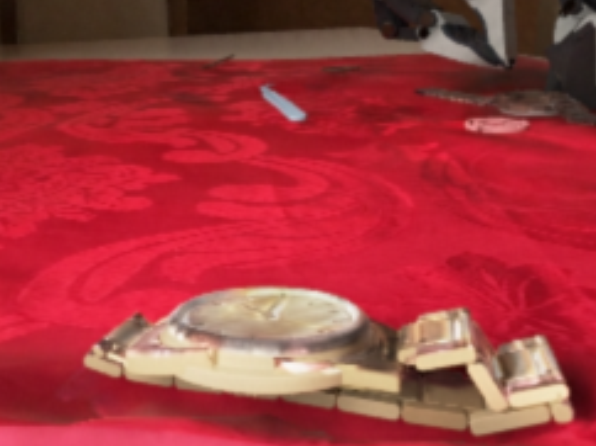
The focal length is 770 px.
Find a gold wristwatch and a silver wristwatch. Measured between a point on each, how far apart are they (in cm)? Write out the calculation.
Gold wristwatch: at (309, 365), depth ~ 12.9 cm
Silver wristwatch: at (540, 102), depth ~ 41.6 cm
Gap across the image ~ 18.6 cm
Depth gap = 41.6 - 12.9 = 28.7 cm
Total distance = sqrt(gap across the image**2 + depth gap**2) = sqrt(18.6**2 + 28.7**2) = 34.2 cm
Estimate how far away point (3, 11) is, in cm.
175.5
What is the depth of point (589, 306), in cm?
18.7
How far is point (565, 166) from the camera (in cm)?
32.7
